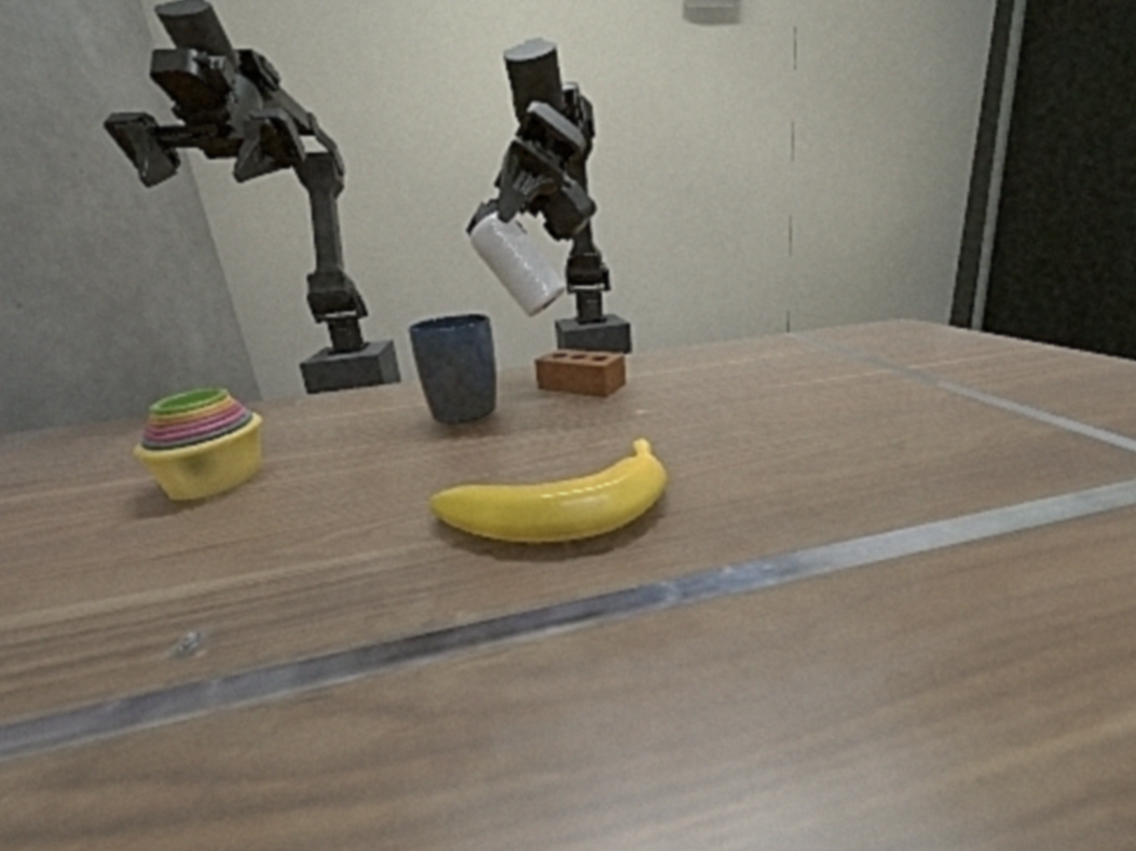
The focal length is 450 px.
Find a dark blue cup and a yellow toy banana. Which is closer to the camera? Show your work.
Dark blue cup: pixel (441, 345), depth ≈ 43.3 cm
Yellow toy banana: pixel (502, 505), depth ≈ 27.1 cm
Depths: 27.1 < 43.3
Closer: yellow toy banana
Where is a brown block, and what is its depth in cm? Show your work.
Location: (579, 378)
Edges: (536, 370), (625, 376)
Size in pixels = √((625 − 536)² + (376 − 370)²) = 89 px
Actual size ≈ 10.8 cm
Depth = focal length × actual size / size in pixels = 450 × 10.8 / 89 = 54.6 cm
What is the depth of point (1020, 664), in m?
0.180
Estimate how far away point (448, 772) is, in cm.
16.1
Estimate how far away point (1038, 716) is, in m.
0.161
